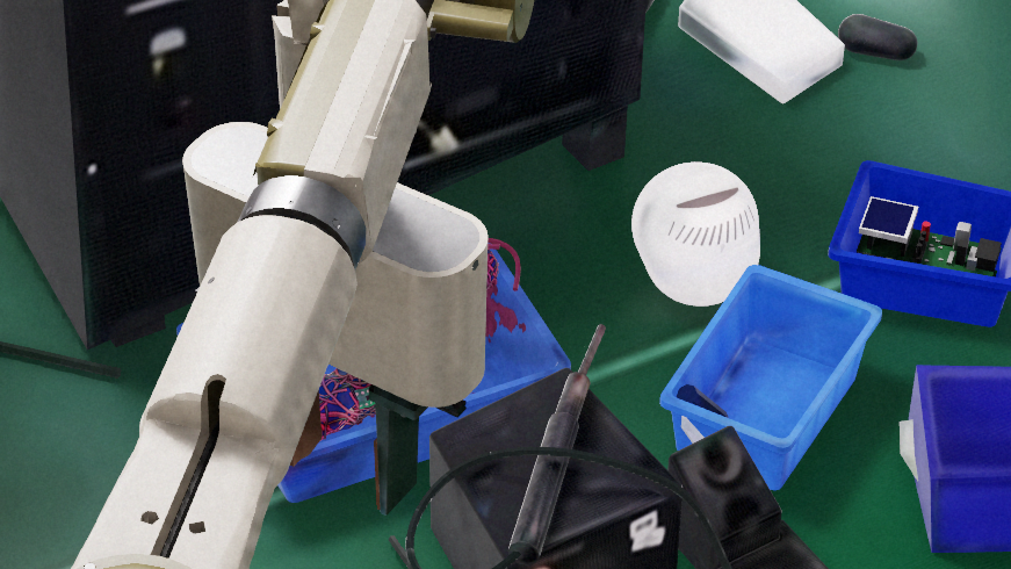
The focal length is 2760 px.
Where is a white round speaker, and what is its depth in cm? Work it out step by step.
Pixel: (706, 254)
Opposite edges: (643, 261), (755, 205)
Size in pixels = √((755 - 643)² + (261 - 205)²) = 125 px
Physical size ≈ 8.1 cm
Depth = focal length × physical size / size in pixels = 2760 × 8.1 / 125 = 178.8 cm
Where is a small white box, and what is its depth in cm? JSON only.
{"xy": [804, 55], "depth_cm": 197.5}
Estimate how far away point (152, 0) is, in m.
1.596
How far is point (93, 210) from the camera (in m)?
1.667
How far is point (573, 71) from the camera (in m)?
1.831
